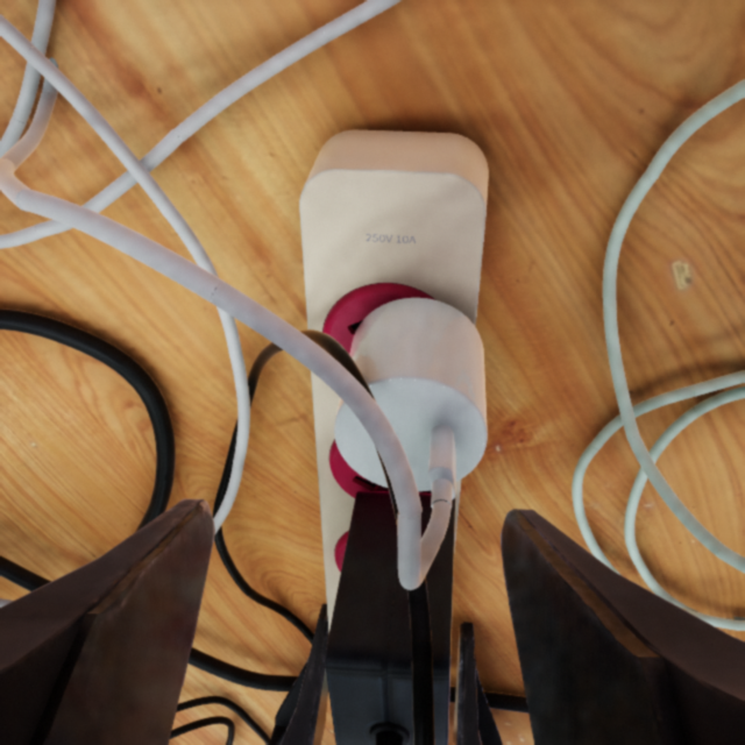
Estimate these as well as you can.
In gripper-forward terms, how far away is the thick black cable at pixel [20, 320] from the tips?
The thick black cable at pixel [20, 320]: 9.2 centimeters.
I need to line up with the thick black cable at pixel [20, 320]. How far sideways?
For the thick black cable at pixel [20, 320]: 11.4 centimeters left.
With 10 centimeters more along my pointing direction, would I still be short of the spot at pixel [262, 469]? (yes/no)
no
L/R offset to the spot at pixel [262, 469] from the tips?
Approximately 4.0 centimeters left.
Need to know: does aligning with the spot at pixel [32, 203] require a leftward move of the jaws? (yes/no)
yes
From fingertips to the spot at pixel [405, 1], what's the distance?
11.7 centimeters in a straight line.
The spot at pixel [32, 203] — how far ahead of the fingertips along the approach axis?
2.0 centimeters more.
